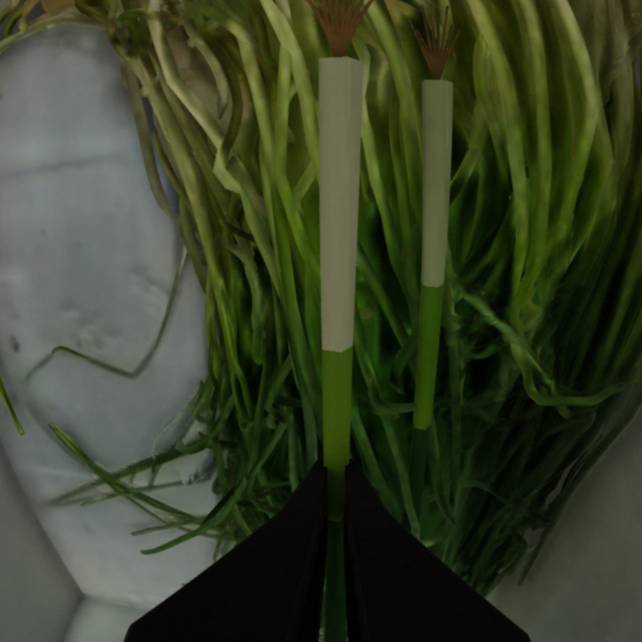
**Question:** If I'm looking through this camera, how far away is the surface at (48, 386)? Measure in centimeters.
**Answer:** Approx. 22.2 centimeters.

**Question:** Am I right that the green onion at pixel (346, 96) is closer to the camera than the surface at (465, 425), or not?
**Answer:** Yes.

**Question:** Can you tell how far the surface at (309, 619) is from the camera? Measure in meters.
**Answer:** Approx. 0.081 meters.

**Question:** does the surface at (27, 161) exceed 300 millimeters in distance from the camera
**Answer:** No.

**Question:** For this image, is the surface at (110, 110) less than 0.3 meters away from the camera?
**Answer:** Yes.

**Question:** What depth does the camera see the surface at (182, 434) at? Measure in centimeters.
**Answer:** Approx. 23.0 centimeters.

